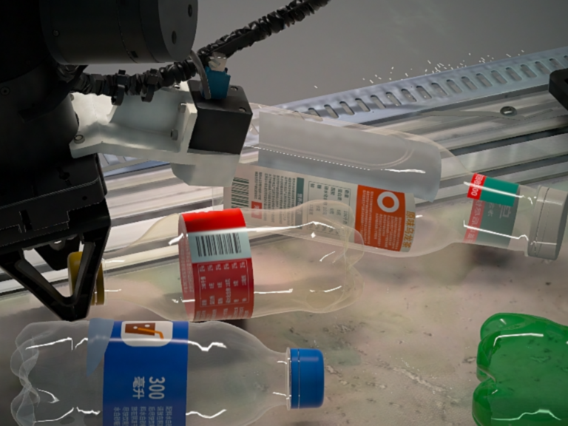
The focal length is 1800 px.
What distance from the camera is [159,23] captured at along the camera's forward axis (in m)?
0.810

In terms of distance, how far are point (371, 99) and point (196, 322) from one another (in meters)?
0.257

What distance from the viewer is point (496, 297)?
1.009 m

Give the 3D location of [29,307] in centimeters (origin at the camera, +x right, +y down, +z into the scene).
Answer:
(-14.1, 5.2, 99.1)

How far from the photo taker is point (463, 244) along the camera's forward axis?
1050 millimetres

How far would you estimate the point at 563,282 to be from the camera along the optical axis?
1.022 meters

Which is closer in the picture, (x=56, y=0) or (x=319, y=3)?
(x=56, y=0)

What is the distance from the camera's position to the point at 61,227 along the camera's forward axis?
2.922 ft

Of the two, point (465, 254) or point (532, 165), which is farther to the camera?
point (532, 165)

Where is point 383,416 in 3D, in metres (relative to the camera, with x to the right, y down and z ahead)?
(0.051, 0.105, 0.923)

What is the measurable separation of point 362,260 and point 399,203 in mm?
49

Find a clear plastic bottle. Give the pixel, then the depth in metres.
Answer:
[209,254], 0.947 metres

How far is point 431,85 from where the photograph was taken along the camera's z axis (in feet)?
3.912

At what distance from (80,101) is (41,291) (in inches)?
4.03

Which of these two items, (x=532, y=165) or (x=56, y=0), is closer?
(x=56, y=0)

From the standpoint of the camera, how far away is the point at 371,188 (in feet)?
3.296

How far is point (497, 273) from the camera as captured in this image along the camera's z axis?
40.46 inches

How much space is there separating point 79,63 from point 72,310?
16.1 cm
